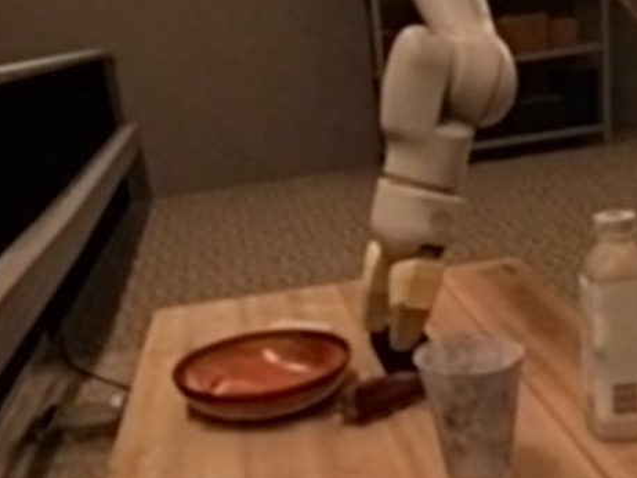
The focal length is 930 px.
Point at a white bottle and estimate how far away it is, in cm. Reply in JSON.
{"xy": [616, 350], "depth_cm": 83.6}
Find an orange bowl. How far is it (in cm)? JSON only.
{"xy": [265, 387], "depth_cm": 108.9}
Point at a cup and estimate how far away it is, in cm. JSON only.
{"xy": [477, 402], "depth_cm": 77.5}
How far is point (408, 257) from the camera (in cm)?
94.2
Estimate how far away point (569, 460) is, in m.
0.850
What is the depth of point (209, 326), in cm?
137.2
